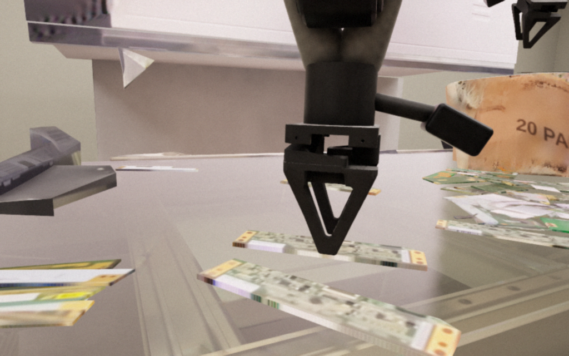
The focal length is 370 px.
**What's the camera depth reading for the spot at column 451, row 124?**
The camera is 25.9 centimetres from the spot at column 451, row 124.

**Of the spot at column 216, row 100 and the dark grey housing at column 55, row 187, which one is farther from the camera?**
The spot at column 216, row 100 is further.

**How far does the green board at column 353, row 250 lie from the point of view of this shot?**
Maybe 30.7 centimetres.

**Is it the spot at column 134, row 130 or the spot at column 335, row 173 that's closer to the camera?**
The spot at column 335, row 173 is in front.

